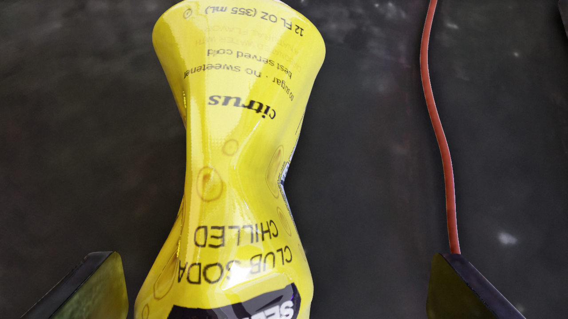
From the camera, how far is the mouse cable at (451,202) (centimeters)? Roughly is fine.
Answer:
14
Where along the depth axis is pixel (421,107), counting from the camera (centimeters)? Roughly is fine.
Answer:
16
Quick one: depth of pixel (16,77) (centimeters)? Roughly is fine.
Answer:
16
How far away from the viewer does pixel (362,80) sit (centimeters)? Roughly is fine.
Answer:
16
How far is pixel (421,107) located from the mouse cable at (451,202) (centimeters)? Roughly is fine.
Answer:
5
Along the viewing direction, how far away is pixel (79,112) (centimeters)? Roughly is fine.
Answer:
16
